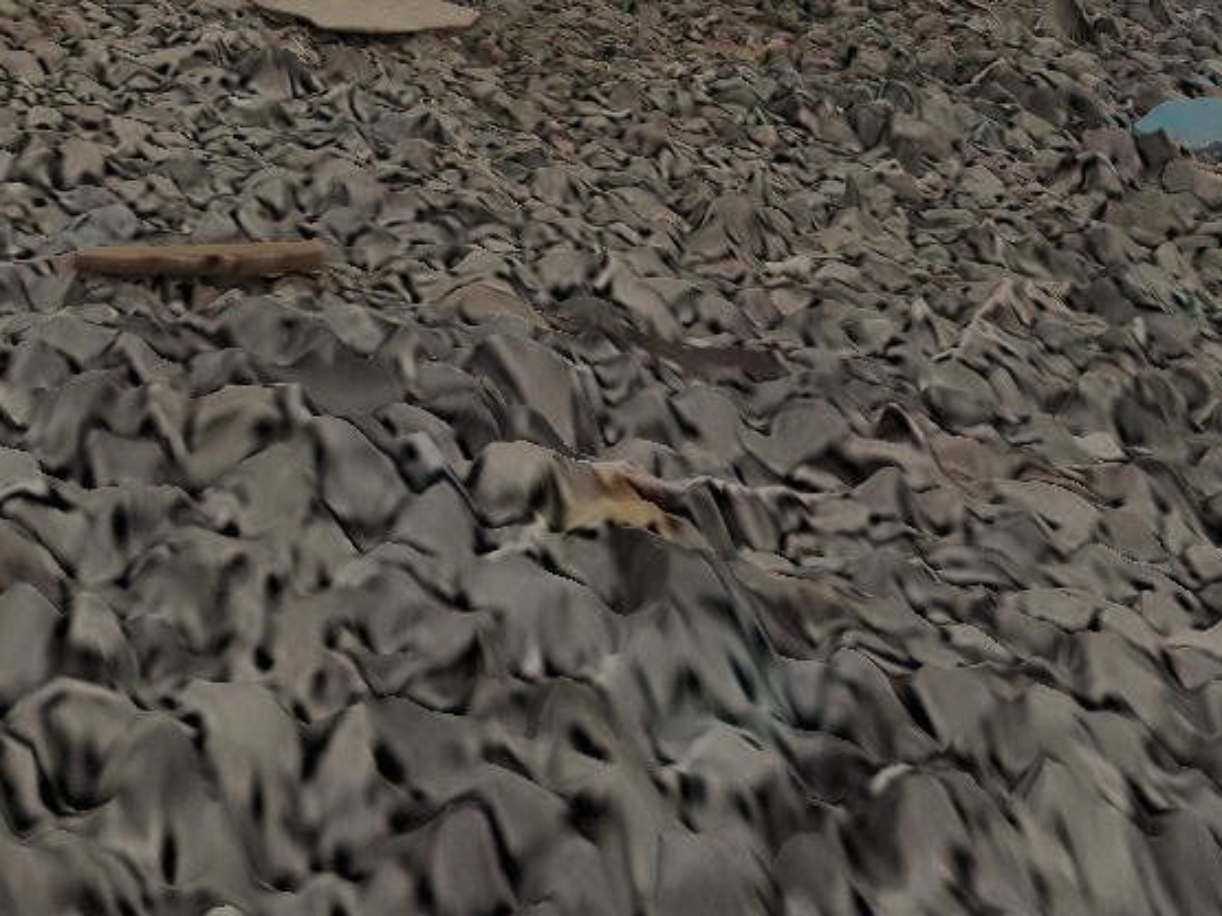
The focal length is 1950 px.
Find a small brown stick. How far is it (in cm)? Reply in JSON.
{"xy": [137, 263], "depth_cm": 66.2}
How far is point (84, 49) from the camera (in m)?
0.873
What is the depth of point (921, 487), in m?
0.630
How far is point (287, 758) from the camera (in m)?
0.439
